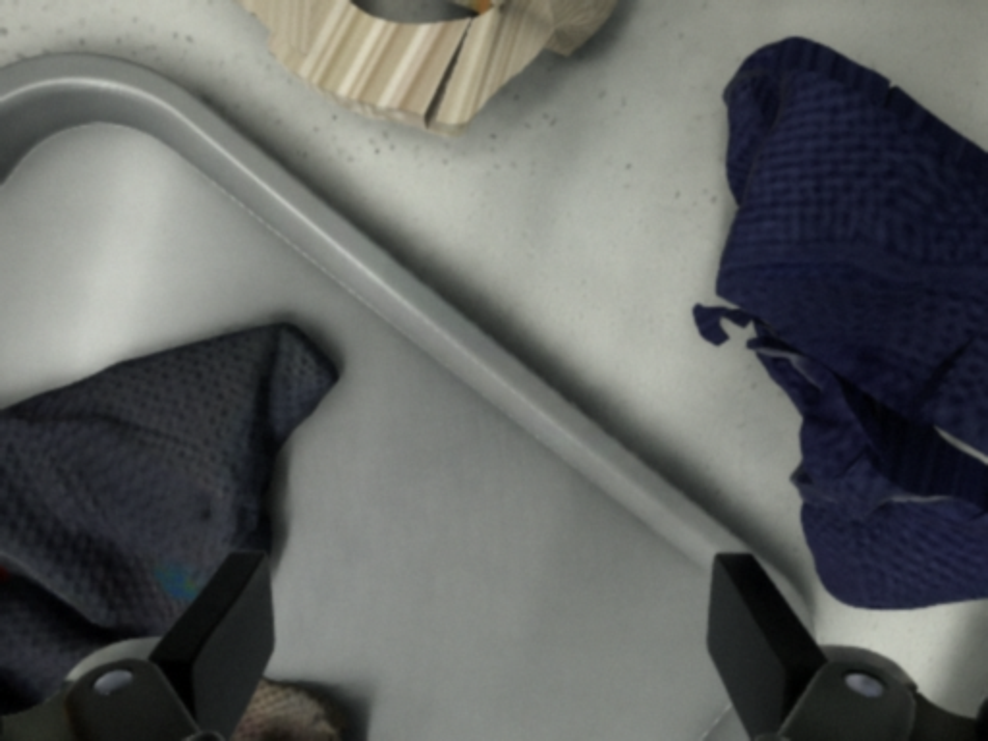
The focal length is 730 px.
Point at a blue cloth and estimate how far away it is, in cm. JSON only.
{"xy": [888, 518], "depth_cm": 27.4}
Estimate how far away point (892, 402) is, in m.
0.244
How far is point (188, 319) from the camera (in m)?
0.278
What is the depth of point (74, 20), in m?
0.257
